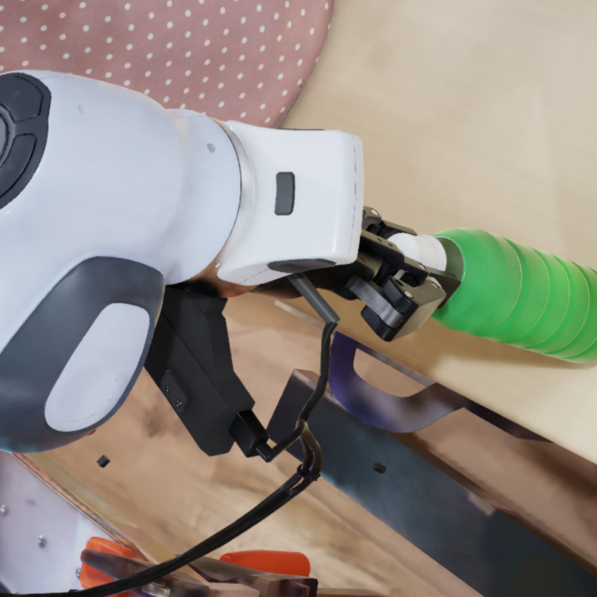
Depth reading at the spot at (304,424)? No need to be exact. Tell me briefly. The range from the camera to the spot at (304,424) is 100cm.
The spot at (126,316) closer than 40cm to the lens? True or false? false
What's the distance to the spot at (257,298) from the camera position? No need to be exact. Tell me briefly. The z-distance from the camera to the spot at (257,298) is 209cm.
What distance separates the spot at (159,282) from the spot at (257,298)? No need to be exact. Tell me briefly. From the spot at (159,282) to the spot at (257,298) it is 118cm.
